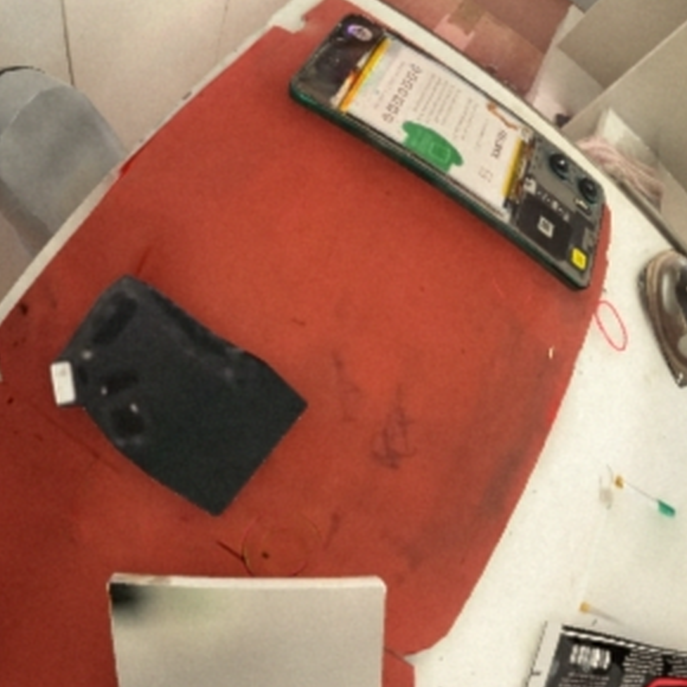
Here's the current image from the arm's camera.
**Compute the depth of the surface at (401,138) in camera coordinates. Answer in a sentence.**
The depth is 22.0 centimeters.

**Could you estimate how far the black flat sheet located at (185,415) is from the camera? Answer in a sentence.**
Its depth is about 16.5 centimeters.

**Along the viewing direction, how far away is the surface at (586,631)? Tell me briefly.**
Roughly 20.2 centimeters from the viewpoint.

**i need the depth for the surface at (117,252)
Tell me briefly.**
About 17.3 centimeters.

